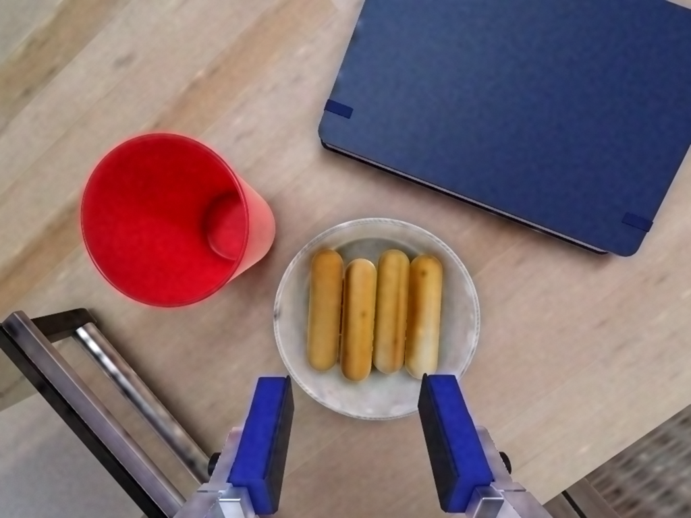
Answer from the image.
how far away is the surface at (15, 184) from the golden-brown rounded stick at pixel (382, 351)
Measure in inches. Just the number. 11.4
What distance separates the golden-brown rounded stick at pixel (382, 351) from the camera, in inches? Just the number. 6.7
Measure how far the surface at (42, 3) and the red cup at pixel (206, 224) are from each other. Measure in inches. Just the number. 7.6
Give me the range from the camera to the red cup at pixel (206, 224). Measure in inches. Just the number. 8.4
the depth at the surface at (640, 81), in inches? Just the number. 6.9
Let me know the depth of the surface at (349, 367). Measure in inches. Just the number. 6.8
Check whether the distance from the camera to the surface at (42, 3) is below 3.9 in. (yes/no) No
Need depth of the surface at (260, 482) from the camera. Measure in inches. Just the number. 3.2
